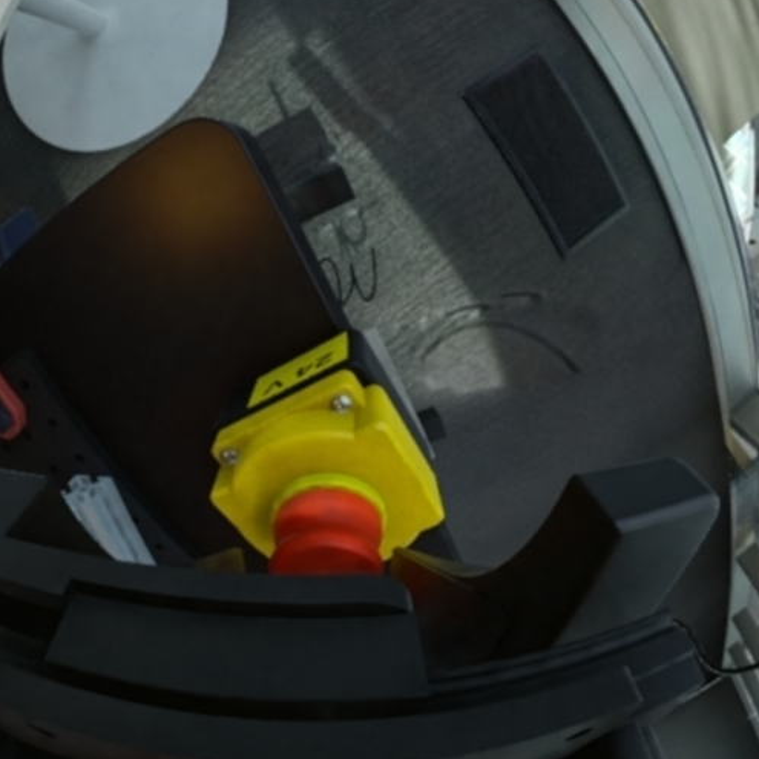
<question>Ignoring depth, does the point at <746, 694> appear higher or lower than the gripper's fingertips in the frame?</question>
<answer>lower</answer>
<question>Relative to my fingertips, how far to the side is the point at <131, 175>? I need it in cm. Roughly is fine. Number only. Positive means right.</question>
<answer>-8</answer>
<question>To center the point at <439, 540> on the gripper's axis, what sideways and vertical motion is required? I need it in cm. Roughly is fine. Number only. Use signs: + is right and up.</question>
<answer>(7, -8)</answer>
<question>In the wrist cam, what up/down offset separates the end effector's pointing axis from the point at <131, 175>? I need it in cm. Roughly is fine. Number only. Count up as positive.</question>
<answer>13</answer>
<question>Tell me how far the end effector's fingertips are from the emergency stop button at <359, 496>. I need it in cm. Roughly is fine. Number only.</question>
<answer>3</answer>
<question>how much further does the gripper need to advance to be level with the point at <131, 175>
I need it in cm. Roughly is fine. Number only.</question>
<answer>7</answer>
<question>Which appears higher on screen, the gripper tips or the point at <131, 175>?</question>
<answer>the point at <131, 175></answer>
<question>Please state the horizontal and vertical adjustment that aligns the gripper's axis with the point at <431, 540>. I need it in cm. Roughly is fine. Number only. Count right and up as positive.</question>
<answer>(7, -8)</answer>
